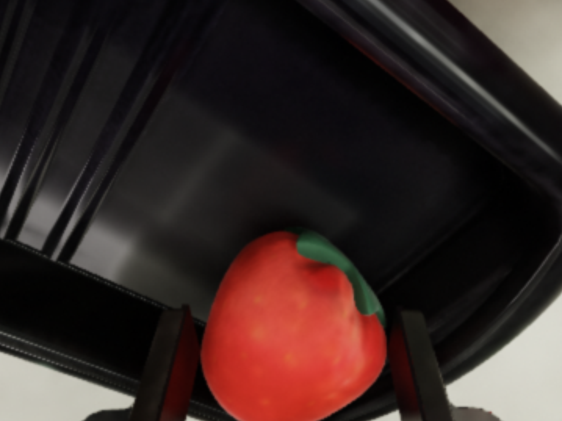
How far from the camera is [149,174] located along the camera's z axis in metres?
0.129

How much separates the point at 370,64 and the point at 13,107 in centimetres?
9.7

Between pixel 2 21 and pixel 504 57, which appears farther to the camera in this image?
pixel 2 21

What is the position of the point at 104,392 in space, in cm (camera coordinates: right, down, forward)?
(-8.2, 8.5, 20.7)

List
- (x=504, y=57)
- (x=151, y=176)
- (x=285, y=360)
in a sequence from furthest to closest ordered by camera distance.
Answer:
(x=151, y=176), (x=285, y=360), (x=504, y=57)

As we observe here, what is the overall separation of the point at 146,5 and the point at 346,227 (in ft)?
0.280

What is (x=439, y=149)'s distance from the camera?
0.120 m

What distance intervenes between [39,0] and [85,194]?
0.055 metres

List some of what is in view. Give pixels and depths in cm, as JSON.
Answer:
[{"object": "toy strawberry", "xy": [277, 365], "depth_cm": 10.2}]

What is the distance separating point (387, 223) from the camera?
137mm

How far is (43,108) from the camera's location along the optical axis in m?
0.116

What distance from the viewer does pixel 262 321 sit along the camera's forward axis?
0.339 ft

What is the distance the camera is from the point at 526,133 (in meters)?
0.085

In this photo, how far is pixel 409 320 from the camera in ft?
0.365

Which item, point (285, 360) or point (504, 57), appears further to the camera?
point (285, 360)

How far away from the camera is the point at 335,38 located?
0.338 ft

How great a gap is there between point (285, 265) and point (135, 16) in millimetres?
70

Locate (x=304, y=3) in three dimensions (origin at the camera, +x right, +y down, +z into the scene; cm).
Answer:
(0.4, -3.7, 7.4)
